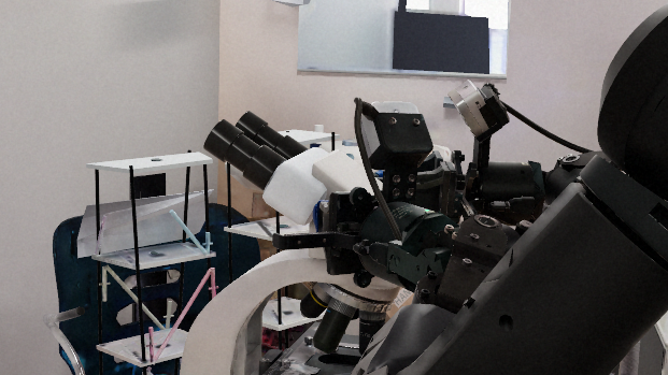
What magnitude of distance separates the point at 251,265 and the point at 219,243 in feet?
0.242

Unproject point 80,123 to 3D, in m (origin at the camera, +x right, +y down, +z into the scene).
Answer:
(-0.541, -0.137, 2.502)

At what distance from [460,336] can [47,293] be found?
200.7cm

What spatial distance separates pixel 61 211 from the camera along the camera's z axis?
8.025 ft

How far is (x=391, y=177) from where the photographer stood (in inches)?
32.33

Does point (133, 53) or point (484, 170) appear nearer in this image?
point (484, 170)

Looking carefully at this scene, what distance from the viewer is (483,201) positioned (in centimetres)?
100.4

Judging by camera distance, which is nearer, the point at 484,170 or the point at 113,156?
the point at 484,170

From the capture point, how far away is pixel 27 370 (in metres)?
2.344

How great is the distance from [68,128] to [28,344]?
45.2 centimetres

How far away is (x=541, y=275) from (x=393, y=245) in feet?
0.904

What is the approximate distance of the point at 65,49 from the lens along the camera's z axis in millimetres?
2404

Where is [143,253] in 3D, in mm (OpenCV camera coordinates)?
(-307, 106, 1894)

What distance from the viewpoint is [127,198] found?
9.172ft

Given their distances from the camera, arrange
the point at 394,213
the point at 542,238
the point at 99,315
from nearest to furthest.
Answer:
the point at 542,238 → the point at 394,213 → the point at 99,315

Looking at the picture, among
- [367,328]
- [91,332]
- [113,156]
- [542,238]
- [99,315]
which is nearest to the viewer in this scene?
[542,238]

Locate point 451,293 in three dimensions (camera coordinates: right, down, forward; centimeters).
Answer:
(6.6, 6.0, 65.8)

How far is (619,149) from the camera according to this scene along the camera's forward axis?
0.517 m

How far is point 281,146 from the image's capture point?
100.3 cm

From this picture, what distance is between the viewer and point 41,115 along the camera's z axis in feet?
7.617

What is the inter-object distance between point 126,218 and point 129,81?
32.42 inches

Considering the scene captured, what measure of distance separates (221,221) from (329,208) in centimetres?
135.3

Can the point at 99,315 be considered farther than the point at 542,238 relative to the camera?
Yes
